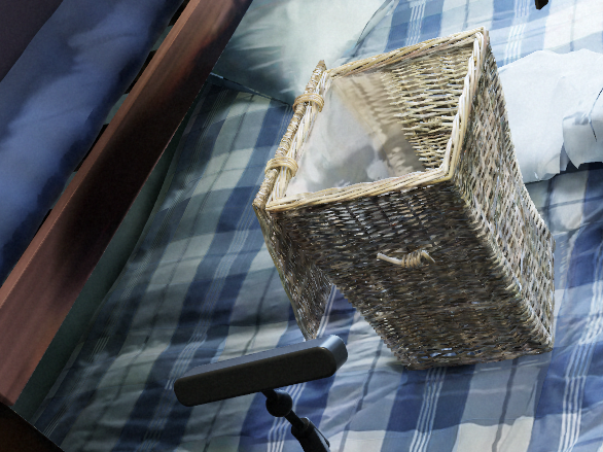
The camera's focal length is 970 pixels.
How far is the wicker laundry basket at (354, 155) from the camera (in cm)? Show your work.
True span: about 57.2 cm
Opposite edges: (369, 57), (433, 367)
Span in the image = sqrt((433 - 369)^2 + (367 - 57)^2) = 317 px
Depth = focal length * true span / span in the image = 970 * 57.2 / 317 = 175.0 cm
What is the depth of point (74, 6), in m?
1.251
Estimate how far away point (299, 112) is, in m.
1.666
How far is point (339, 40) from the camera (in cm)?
274.7
